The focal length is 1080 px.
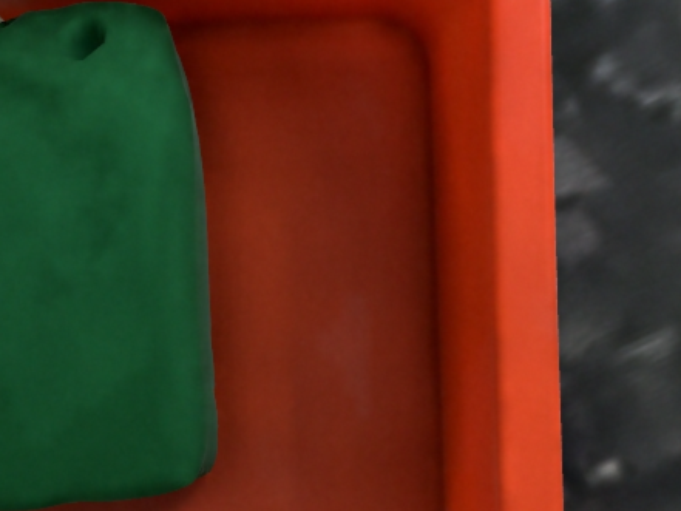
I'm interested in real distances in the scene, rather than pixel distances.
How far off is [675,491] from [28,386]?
15.1 centimetres

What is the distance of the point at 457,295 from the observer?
0.232 metres

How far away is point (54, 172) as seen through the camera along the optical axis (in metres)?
0.212

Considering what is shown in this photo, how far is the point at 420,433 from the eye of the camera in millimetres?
258

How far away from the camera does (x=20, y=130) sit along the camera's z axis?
0.214 metres

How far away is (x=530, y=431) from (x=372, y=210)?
0.078 m

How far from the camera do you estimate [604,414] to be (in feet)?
0.851

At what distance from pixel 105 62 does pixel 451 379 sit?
10.1 centimetres

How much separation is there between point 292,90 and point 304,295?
4.9cm

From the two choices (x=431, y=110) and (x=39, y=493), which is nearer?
(x=39, y=493)

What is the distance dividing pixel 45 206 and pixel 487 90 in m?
0.088

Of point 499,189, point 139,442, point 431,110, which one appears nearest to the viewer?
point 499,189

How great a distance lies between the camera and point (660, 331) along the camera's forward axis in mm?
259

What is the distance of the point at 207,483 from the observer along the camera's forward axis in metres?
0.261

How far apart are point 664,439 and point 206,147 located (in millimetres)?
130

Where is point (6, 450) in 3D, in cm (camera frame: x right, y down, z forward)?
(-6.7, 3.9, 21.9)

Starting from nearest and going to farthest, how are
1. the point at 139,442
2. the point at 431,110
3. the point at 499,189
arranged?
the point at 499,189, the point at 139,442, the point at 431,110

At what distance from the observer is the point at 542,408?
19.9 centimetres

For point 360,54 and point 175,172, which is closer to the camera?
point 175,172

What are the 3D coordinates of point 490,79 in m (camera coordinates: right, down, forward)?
(0.028, -0.033, 0.199)

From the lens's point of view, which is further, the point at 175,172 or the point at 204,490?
the point at 204,490

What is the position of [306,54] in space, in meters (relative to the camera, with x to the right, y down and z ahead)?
(-0.008, -0.048, 0.258)

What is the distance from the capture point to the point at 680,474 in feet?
0.849
